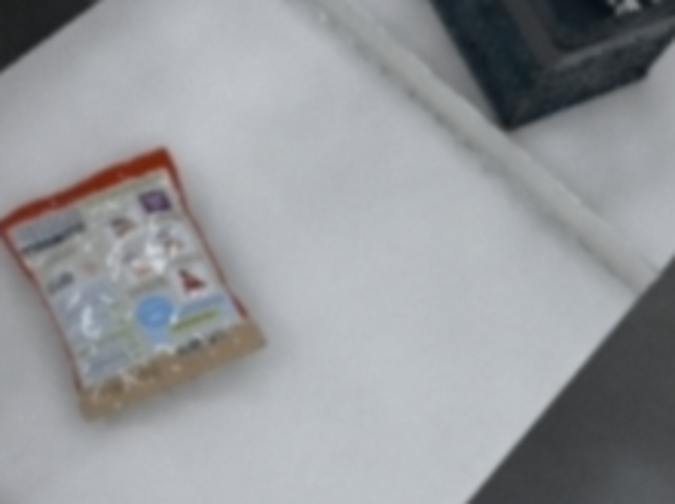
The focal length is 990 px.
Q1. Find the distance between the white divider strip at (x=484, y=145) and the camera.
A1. 1.055 metres.

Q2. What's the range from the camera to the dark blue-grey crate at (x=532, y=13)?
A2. 0.954 metres.

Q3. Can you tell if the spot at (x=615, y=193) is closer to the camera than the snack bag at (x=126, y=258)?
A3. No.

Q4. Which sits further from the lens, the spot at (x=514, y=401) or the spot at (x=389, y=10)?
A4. The spot at (x=389, y=10).

